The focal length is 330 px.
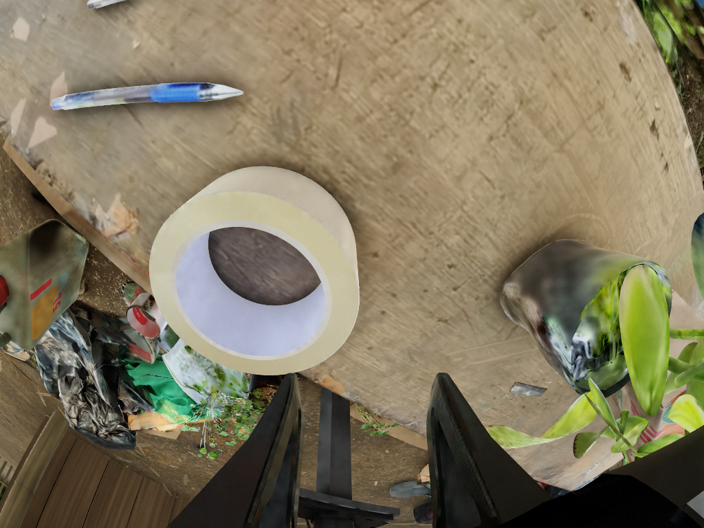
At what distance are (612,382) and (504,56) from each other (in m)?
0.197

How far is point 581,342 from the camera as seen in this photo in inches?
5.38

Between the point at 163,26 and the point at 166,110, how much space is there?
5.0 centimetres

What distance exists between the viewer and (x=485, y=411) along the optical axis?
0.282m

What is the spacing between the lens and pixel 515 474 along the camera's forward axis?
0.063m

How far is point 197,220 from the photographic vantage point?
13.2 cm

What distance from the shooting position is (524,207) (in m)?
0.182

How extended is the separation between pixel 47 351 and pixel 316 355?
936 millimetres

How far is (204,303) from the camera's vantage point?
0.578 feet

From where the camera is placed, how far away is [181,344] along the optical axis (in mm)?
547

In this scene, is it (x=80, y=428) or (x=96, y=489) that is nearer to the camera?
(x=80, y=428)

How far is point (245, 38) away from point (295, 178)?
0.081m

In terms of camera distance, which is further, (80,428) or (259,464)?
(80,428)

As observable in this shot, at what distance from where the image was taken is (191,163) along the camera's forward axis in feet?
0.542

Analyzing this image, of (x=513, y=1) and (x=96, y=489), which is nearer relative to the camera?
(x=513, y=1)

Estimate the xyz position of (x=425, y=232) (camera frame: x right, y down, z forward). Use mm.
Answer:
(44, -18, 190)

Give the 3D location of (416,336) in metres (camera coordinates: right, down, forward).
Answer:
(0.046, 0.052, 0.229)
